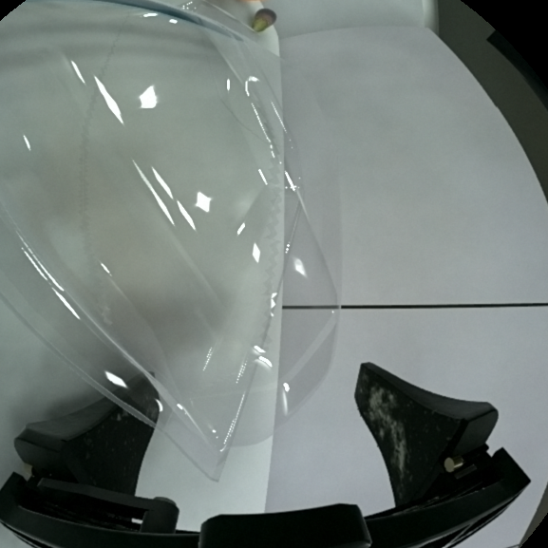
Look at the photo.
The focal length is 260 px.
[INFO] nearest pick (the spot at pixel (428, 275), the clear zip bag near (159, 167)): the clear zip bag near (159, 167)
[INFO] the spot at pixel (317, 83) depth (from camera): 46.2 cm
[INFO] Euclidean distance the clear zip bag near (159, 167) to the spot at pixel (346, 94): 56.0 cm
